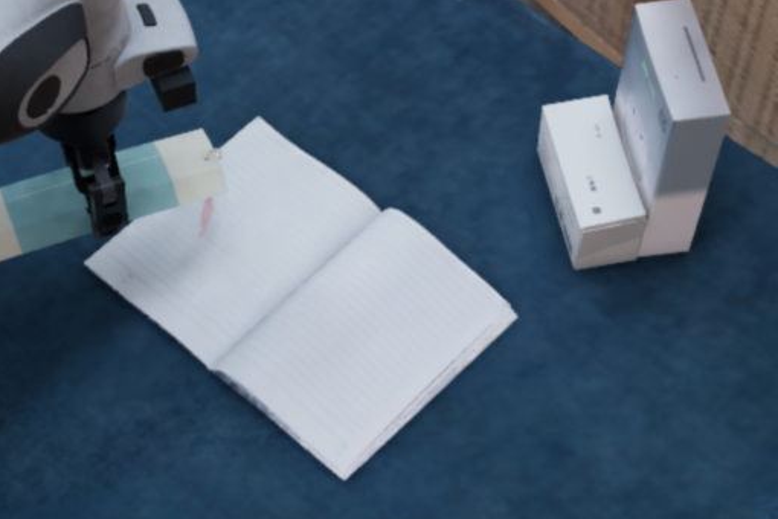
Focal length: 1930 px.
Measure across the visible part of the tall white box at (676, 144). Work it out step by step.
Actual span ≈ 20.3 cm
Edges: (652, 1), (693, 236)
Span in the image = √((693 − 652)² + (236 − 1)²) = 239 px
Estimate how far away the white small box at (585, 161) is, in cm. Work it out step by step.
Actual span ≈ 14.2 cm
Edges: (567, 102), (616, 262)
Span in the image = √((616 − 567)² + (262 − 102)²) = 167 px
Distance = focal length × actual span / span in the image = 1930 × 14.2 / 167 = 164.1 cm
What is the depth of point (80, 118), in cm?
137.0
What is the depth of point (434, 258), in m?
1.599
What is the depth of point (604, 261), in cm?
161.2
